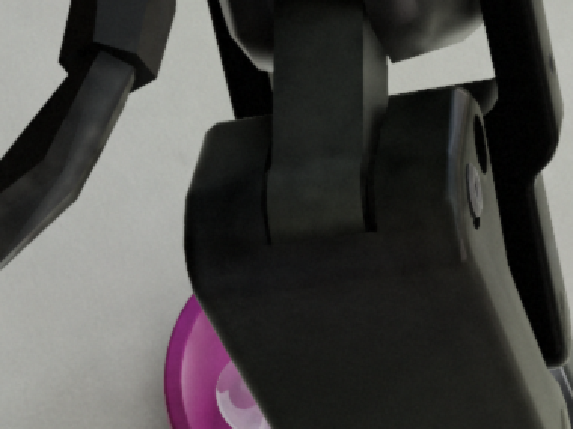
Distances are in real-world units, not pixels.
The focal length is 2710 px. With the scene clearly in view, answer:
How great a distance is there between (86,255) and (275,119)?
0.825ft

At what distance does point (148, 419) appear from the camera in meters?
0.493

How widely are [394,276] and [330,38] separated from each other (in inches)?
1.05

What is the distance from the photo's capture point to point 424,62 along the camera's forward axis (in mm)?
535

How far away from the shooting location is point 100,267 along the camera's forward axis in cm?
50.7

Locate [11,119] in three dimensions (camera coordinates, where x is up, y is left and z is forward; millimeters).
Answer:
(18, 53, 520)

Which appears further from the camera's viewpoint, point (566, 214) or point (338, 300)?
point (566, 214)

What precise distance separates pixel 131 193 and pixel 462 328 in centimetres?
26.2

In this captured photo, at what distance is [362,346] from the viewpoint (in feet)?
0.855

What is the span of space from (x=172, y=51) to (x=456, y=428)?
266mm

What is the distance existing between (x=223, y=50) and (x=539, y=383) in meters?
0.050

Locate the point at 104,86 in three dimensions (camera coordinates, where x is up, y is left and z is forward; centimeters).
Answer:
(0.9, 1.3, 19.5)

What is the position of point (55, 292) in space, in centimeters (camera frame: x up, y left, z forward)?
(-1.4, 4.3, 50.3)

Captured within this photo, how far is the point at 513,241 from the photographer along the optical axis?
297 mm

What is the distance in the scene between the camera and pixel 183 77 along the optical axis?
0.529 metres

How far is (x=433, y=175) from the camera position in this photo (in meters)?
0.250

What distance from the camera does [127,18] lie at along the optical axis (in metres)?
0.197

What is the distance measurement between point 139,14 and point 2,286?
12.19 inches

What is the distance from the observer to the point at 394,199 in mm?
249
